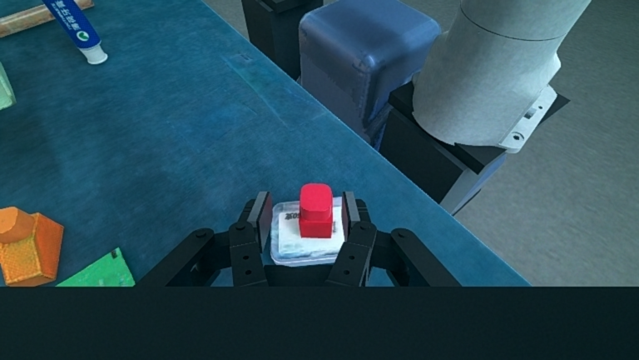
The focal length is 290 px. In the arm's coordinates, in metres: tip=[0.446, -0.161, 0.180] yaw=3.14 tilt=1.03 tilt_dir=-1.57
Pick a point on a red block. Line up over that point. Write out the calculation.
Red block: at (317, 217)
Where the gripper would land: (311, 269)
Gap right in the picture ≈ 0.007 m
Gap up in the picture ≈ 0.025 m
Picture right, in the arm's axes = (cos(yaw), sin(yaw)) = (cos(3.14), sin(3.14)) = (-1.000, 0.002)
Picture up, in the arm's axes = (-sin(yaw), cos(yaw)) = (-0.002, -1.000)
Move = gap right * picture right + gap up * picture up = 0.007 * (-1.000, 0.002) + 0.025 * (-0.002, -1.000) = (-0.007, -0.025) m
Target = tip + move = (0.446, -0.161) + (-0.007, -0.025) = (0.439, -0.186) m
Distance to move = sqrt((-0.007)^2 + (-0.025)^2) = 0.026 m
Lined up already (within 0.02 m)? 0.026 >= 0.02, so no
